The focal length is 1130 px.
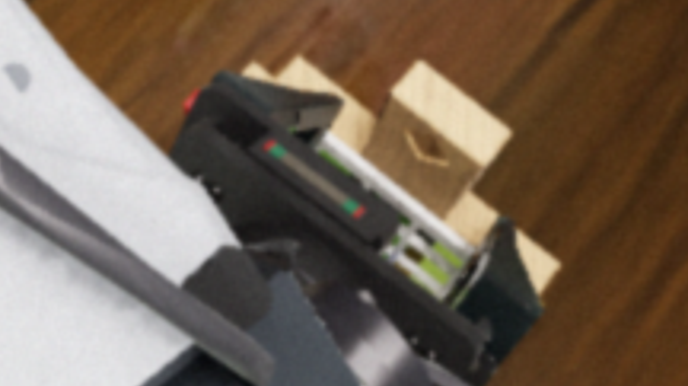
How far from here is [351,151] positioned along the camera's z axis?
427 millimetres

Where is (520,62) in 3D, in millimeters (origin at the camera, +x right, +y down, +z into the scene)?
(93, -69, 602)

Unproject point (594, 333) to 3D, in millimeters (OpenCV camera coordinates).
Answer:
(122, 68, 556)

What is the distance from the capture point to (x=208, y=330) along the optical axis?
0.486ft

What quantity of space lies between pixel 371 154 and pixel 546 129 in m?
0.195

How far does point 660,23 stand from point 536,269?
10.09 inches

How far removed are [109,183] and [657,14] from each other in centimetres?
52.6

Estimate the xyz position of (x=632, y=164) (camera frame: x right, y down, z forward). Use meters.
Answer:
(0.149, -0.015, 0.592)

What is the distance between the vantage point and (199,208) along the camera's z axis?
0.160 m

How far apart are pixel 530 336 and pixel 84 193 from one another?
0.425 meters

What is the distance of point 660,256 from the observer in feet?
1.890

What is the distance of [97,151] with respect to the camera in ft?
0.499

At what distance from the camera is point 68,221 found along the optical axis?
0.445 feet

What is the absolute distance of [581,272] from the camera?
1.856 feet

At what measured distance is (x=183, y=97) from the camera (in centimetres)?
56.4

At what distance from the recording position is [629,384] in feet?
1.803
